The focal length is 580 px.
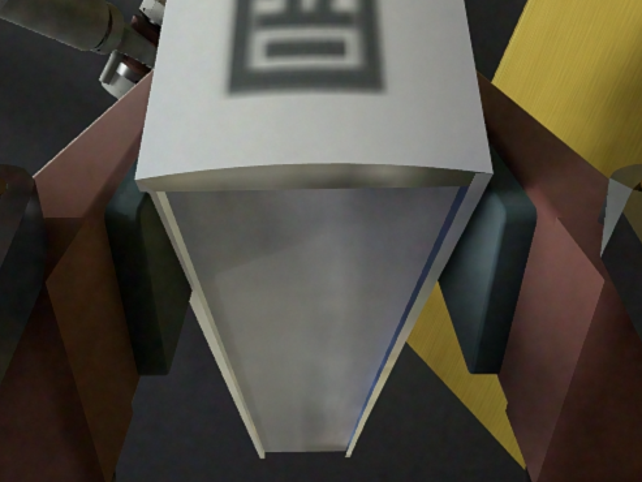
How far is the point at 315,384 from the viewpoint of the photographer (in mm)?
121

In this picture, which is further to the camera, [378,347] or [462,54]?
[378,347]

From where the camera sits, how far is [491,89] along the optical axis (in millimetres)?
78

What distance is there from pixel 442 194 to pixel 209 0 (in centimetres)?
3.1

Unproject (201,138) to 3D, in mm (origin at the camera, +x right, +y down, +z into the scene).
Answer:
(-11, -9, 52)

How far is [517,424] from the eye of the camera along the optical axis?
0.179 ft

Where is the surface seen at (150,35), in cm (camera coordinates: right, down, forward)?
(-21.1, -25.3, 72.7)

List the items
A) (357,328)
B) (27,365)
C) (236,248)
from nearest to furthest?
(27,365)
(236,248)
(357,328)

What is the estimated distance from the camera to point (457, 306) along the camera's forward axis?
2.56 inches

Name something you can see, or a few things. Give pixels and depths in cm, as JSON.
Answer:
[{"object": "white book", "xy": [293, 172], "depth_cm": 5.1}]

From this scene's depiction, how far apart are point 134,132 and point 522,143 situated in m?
0.041

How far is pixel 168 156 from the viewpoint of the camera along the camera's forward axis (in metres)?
0.051

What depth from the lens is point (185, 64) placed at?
57 mm

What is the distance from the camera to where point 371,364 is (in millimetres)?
109

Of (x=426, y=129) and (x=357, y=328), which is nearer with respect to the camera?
(x=426, y=129)

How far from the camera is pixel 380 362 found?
0.108 metres
